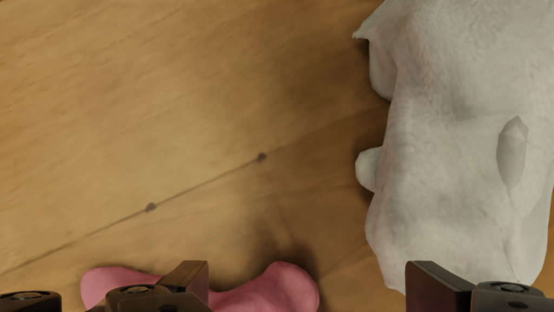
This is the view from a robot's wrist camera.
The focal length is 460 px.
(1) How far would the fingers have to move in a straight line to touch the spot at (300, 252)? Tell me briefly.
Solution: I'd put it at 121mm.
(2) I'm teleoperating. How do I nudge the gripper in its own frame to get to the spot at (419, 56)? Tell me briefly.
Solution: The gripper should go 53mm right, 87mm up and 60mm forward.
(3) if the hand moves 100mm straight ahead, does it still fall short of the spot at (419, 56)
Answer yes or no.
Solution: no
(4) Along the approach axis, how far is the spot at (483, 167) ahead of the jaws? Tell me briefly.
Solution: Something like 43mm.
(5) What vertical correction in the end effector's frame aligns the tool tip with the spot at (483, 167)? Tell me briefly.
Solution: Move the gripper 38mm up.
